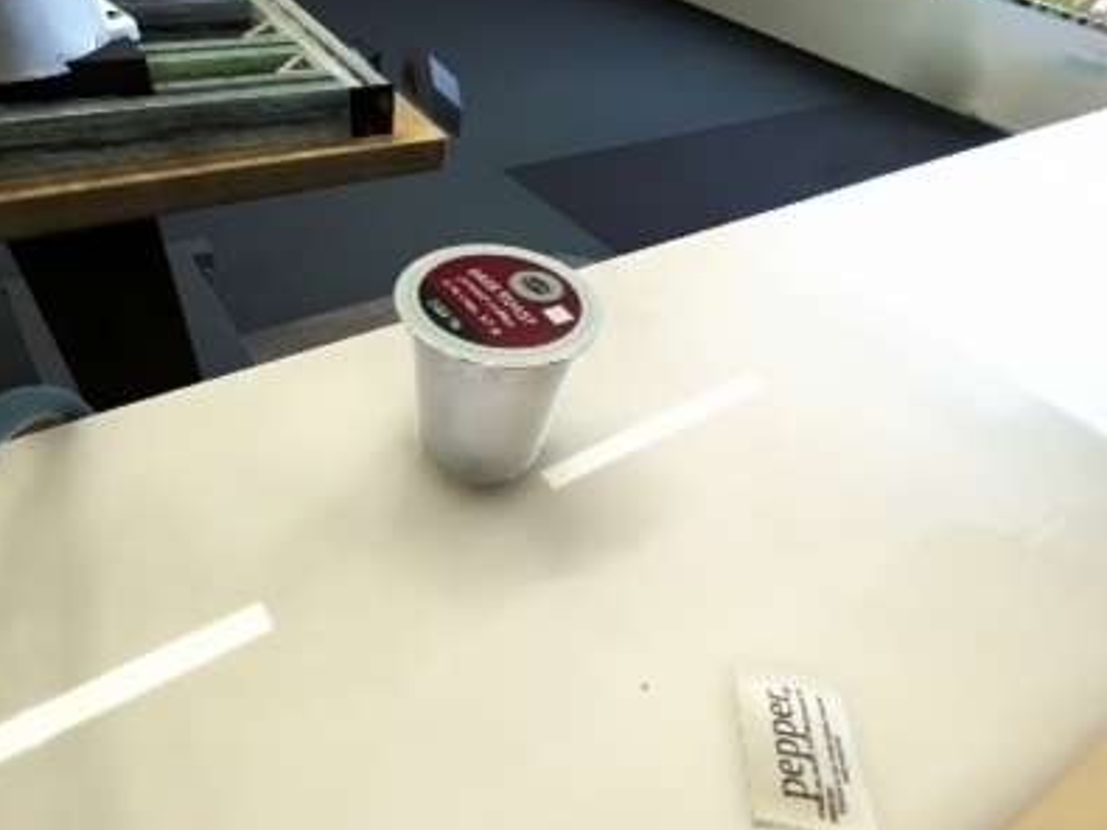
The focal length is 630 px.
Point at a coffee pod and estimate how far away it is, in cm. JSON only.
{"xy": [497, 402], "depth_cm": 14.9}
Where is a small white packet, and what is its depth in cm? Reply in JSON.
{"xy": [800, 792], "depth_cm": 12.9}
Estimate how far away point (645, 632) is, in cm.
15.1
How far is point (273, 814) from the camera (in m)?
0.118
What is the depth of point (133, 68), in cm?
42.5
